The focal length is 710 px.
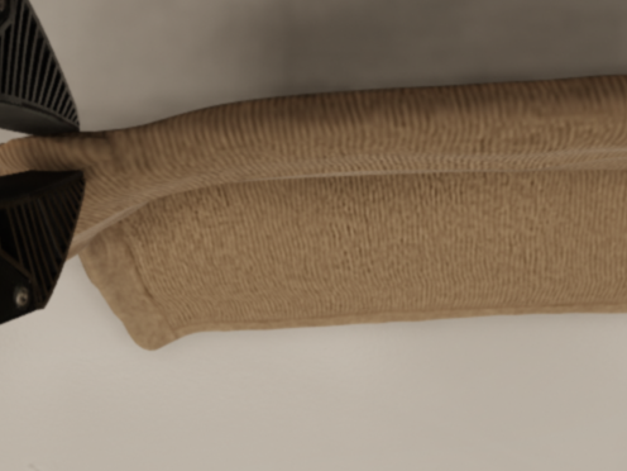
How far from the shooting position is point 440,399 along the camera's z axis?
359 mm

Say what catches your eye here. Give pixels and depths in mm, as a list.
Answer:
- long brown towel (245, 213): 288 mm

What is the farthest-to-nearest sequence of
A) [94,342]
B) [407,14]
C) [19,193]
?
1. [94,342]
2. [407,14]
3. [19,193]

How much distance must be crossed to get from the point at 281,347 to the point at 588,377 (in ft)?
0.493

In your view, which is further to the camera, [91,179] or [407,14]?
[407,14]

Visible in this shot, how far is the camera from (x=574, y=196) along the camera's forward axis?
0.274 meters

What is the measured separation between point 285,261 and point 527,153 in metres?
0.129

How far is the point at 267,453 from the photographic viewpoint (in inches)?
15.45

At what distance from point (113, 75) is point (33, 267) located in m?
0.134

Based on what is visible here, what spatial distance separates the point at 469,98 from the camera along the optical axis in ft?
0.612

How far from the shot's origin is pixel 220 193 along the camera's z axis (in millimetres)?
282

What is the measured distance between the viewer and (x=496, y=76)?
10.30 inches

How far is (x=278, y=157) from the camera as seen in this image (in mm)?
206

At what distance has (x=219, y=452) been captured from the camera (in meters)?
0.395

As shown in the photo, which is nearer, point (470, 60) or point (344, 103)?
point (344, 103)

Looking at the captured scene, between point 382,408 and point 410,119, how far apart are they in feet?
0.703

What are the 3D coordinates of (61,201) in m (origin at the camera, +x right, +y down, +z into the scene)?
(-0.062, -0.008, 0.174)

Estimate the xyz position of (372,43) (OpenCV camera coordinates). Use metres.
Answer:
(0.022, -0.071, 0.258)
